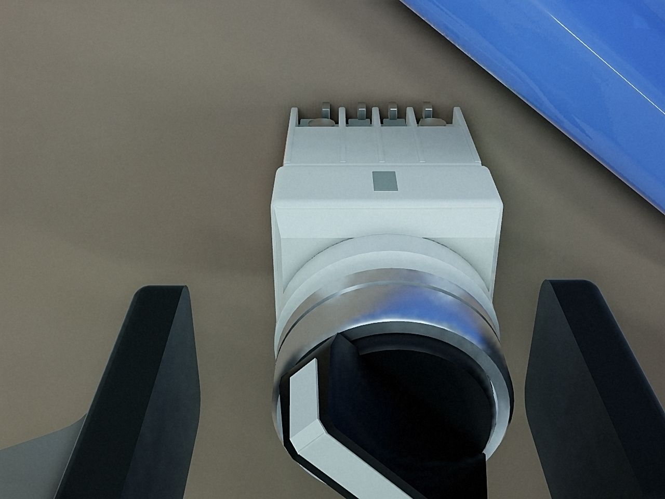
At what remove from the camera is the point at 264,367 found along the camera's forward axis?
16.2 cm

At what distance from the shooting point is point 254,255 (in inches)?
5.85

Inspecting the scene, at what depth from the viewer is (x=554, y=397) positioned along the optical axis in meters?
0.093

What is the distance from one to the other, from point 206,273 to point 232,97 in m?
0.036

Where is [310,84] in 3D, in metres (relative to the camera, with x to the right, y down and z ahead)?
(-0.004, -0.028, 0.132)

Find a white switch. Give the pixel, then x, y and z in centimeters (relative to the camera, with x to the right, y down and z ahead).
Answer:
(349,395), at (0.2, 1.5, 7.9)

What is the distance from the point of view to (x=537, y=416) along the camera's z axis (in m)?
0.101

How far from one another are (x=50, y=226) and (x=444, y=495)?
0.095 m

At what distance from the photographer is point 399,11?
126mm

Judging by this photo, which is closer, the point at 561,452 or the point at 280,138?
the point at 561,452

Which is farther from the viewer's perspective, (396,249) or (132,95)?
(132,95)

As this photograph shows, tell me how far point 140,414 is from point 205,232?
0.239 ft

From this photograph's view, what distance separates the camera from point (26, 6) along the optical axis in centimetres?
12.6

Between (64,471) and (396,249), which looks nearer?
(64,471)

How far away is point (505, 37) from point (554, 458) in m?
0.052

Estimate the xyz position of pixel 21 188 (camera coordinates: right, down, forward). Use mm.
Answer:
(-56, -11, 142)

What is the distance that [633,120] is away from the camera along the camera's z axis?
0.342ft

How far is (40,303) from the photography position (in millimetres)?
154
